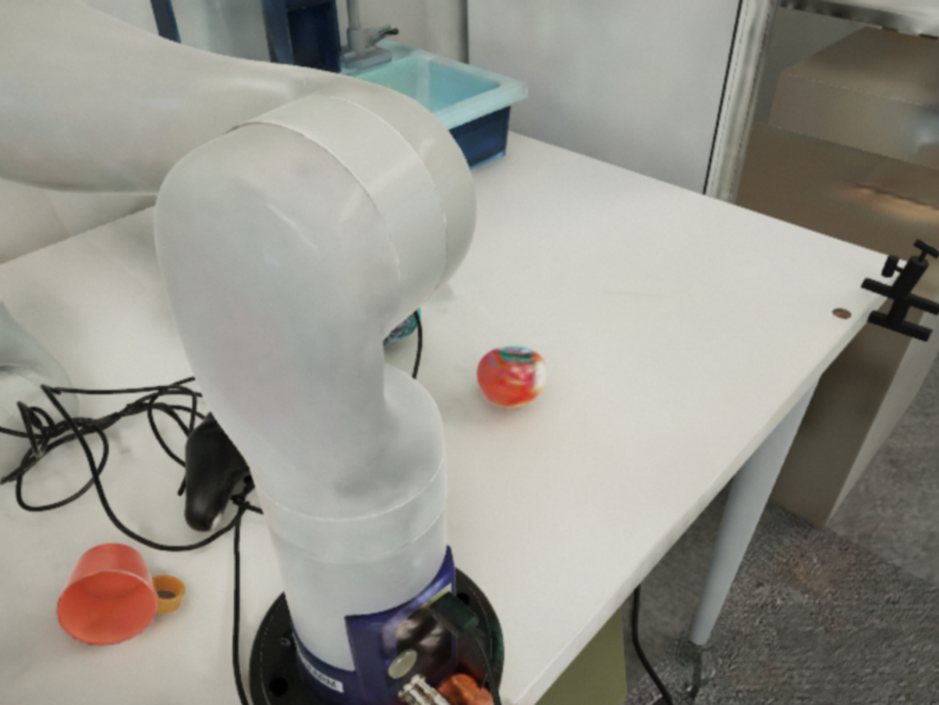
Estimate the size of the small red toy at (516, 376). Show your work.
Physical span ≈ 6.1 cm
Edge pixels: (476, 376), (547, 376)
Span in pixels = 547 - 476 = 71 px
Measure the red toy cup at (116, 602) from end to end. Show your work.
Physical span ≈ 6.1 cm
Edge pixels: (71, 571), (149, 625)
Span in pixels = √((149 - 71)² + (625 - 571)²) = 95 px
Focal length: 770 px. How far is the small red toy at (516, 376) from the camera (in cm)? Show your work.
Distance = focal length × physical span / span in pixels = 770 × 6.1 / 71 = 66.2 cm
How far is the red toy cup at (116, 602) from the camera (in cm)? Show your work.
Distance = focal length × physical span / span in pixels = 770 × 6.1 / 95 = 49.4 cm
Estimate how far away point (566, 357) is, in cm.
74.4
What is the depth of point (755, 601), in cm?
140.4
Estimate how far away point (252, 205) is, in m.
0.241
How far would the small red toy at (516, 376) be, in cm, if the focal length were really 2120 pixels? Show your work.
Distance = focal length × physical span / span in pixels = 2120 × 6.1 / 71 = 182.1 cm
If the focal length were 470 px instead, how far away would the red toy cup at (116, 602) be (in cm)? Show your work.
Distance = focal length × physical span / span in pixels = 470 × 6.1 / 95 = 30.2 cm
